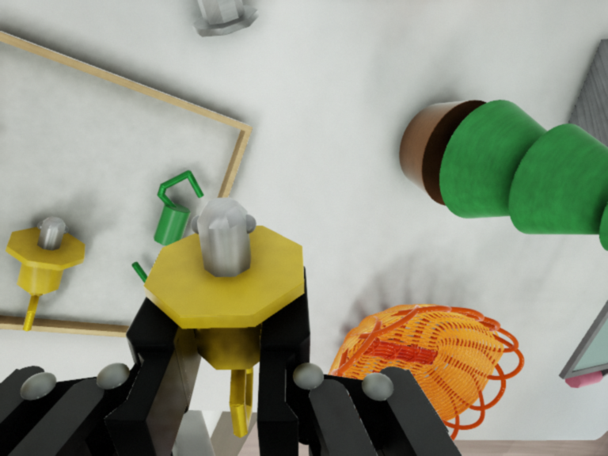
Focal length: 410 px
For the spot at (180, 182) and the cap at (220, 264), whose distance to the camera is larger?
Checking the spot at (180, 182) against the cap at (220, 264), the farther from the camera turns out to be the spot at (180, 182).
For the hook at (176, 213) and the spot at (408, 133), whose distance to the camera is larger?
Checking the hook at (176, 213) against the spot at (408, 133), the farther from the camera turns out to be the spot at (408, 133).
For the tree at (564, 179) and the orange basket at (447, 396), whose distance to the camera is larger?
Checking the tree at (564, 179) against the orange basket at (447, 396), the farther from the camera turns out to be the orange basket.
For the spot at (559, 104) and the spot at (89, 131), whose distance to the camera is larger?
Checking the spot at (559, 104) against the spot at (89, 131), the farther from the camera turns out to be the spot at (559, 104).
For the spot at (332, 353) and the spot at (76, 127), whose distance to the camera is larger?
Checking the spot at (332, 353) against the spot at (76, 127), the farther from the camera turns out to be the spot at (332, 353).
